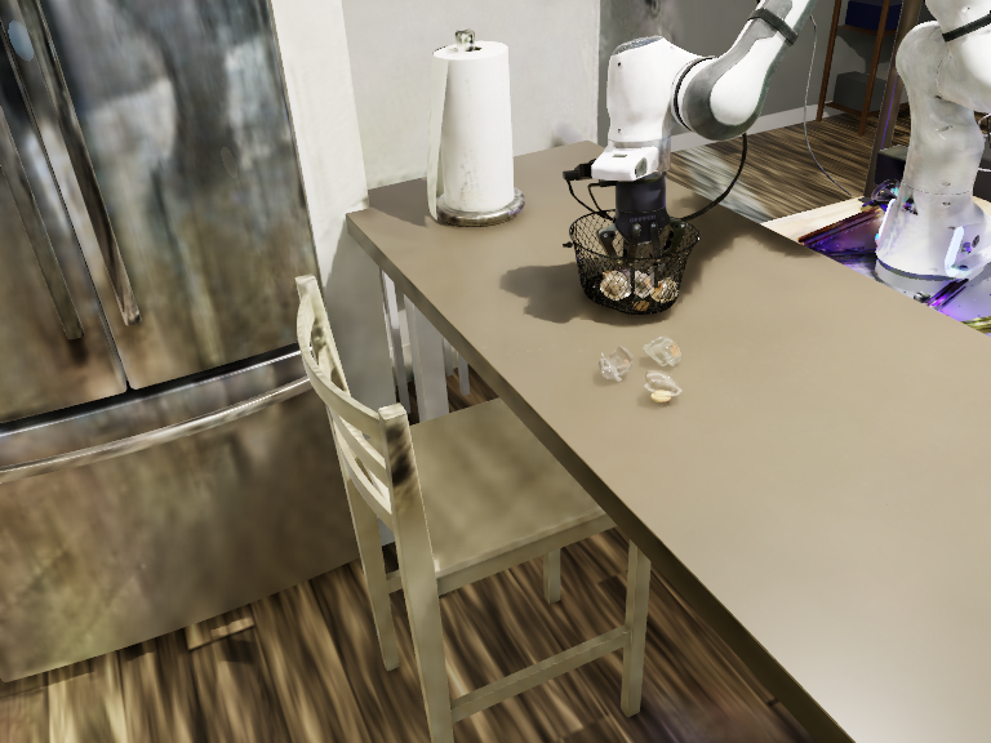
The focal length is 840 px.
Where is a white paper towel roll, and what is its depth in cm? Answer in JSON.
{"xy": [469, 173], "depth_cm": 155.2}
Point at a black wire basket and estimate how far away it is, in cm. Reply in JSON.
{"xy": [596, 299], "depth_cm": 132.2}
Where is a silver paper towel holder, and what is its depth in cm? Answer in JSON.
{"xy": [445, 216], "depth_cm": 159.6}
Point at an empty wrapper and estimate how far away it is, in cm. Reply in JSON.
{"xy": [610, 369], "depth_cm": 112.0}
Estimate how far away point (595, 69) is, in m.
2.551
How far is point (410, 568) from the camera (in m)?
1.229
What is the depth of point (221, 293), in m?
1.574
